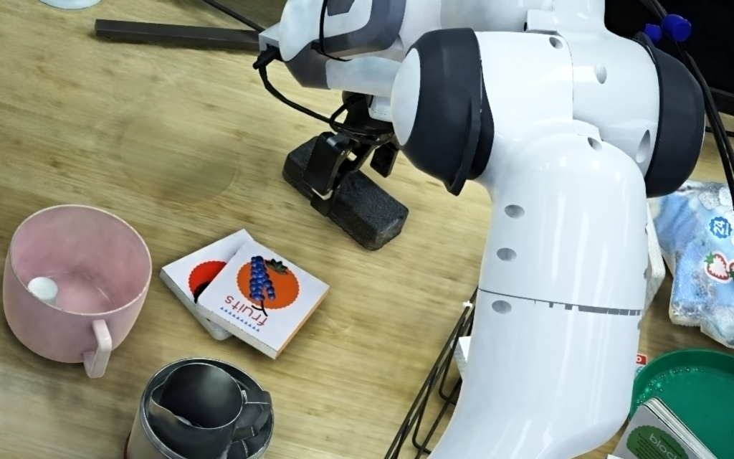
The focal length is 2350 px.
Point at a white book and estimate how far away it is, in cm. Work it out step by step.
Position in the image: (249, 297)
Endpoints: (219, 272), (303, 323)
Span in the image = √((303 - 219)² + (323 - 272)²) = 98 px
Real span ≈ 9.2 cm
Distance from the camera = focal length · real span / span in the image = 2350 · 9.2 / 98 = 220.6 cm
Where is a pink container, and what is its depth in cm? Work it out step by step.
Position in the image: (89, 310)
Endpoints: (40, 355), (104, 210)
Span in the image = √((104 - 40)² + (355 - 210)²) = 158 px
Real span ≈ 14.3 cm
Distance from the camera = focal length · real span / span in the image = 2350 · 14.3 / 158 = 212.7 cm
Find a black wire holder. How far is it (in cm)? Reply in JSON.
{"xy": [446, 363], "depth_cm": 212.7}
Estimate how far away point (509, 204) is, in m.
1.529
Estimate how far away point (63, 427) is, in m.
2.034
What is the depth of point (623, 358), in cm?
152.4
